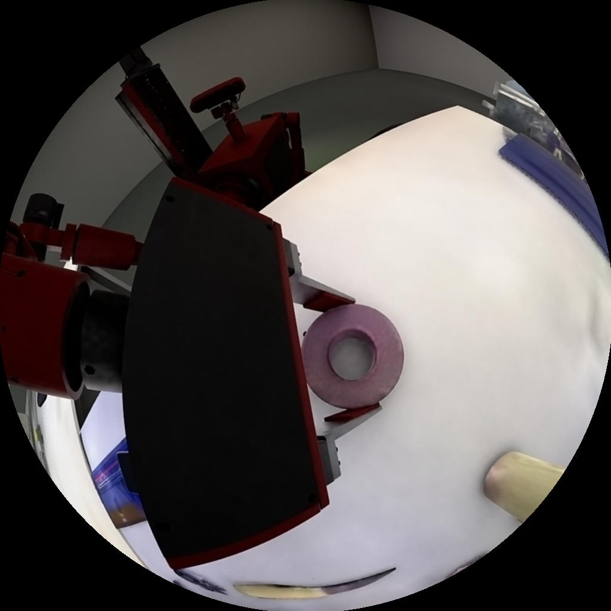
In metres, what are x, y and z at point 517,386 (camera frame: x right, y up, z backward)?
(0.225, -0.086, -0.132)

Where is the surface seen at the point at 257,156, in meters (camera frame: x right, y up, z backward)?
(-0.122, 0.381, -0.438)

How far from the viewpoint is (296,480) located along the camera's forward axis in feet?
0.207

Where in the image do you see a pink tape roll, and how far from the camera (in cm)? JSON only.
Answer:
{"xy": [388, 342], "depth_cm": 15.1}

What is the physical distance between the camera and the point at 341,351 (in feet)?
0.646

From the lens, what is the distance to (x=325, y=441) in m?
0.086

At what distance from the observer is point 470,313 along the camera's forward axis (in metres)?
0.176

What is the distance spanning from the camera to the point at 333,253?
238 mm

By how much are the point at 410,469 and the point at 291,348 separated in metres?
0.176

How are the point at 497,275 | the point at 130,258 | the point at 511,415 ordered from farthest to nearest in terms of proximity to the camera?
1. the point at 130,258
2. the point at 497,275
3. the point at 511,415

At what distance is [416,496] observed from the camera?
0.125 meters

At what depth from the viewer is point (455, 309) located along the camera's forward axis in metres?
0.182

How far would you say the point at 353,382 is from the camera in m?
0.145

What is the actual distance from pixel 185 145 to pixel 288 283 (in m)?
0.759

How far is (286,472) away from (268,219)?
0.130 meters

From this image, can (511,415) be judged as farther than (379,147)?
No

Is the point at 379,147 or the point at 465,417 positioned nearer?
the point at 465,417

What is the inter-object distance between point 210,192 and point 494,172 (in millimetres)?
472
